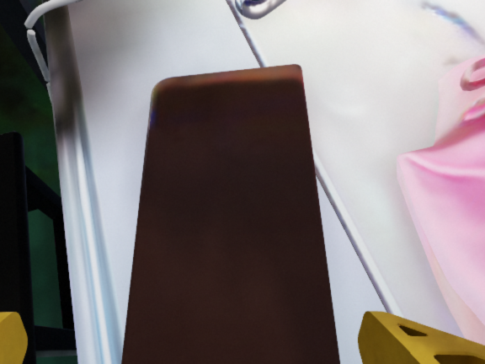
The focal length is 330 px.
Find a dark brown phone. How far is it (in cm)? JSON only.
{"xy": [258, 270], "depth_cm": 12.7}
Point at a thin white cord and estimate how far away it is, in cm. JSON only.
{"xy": [37, 13], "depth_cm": 20.5}
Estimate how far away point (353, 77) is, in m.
0.178
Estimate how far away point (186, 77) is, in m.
0.173
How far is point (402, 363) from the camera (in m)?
0.075
